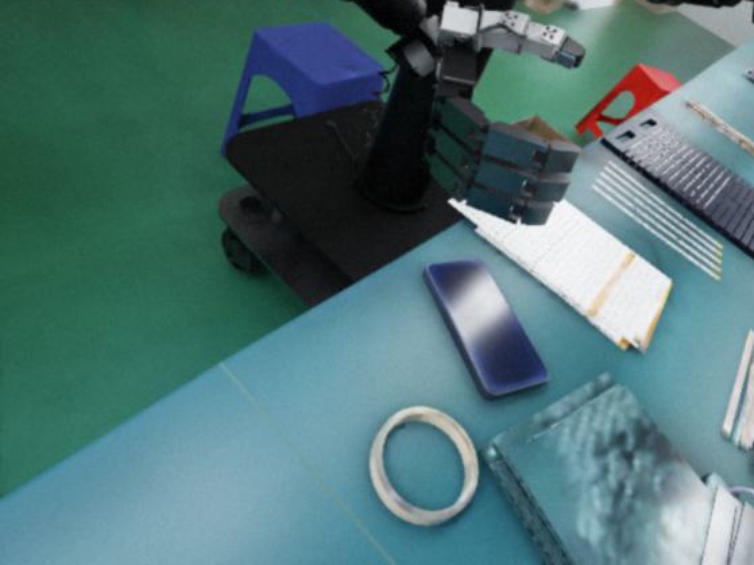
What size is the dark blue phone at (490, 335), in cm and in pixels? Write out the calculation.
Actual span ≈ 15.9 cm
Opposite edges: (453, 261), (519, 393)
Apparent span = √((519 − 453)² + (393 − 261)²) = 148 px
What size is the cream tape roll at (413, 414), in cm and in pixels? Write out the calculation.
Actual span ≈ 8.7 cm
Opposite edges: (383, 425), (464, 506)
Apparent span = √((464 − 383)² + (506 − 425)²) = 115 px
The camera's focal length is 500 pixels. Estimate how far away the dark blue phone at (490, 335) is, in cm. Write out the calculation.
Depth = focal length × actual span / apparent span = 500 × 15.9 / 148 = 53.7 cm
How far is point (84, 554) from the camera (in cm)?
29.9
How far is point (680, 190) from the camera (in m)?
0.927
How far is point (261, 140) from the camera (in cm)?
113.9
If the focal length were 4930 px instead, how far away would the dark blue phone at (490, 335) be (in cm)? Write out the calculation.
Depth = focal length × actual span / apparent span = 4930 × 15.9 / 148 = 529.6 cm
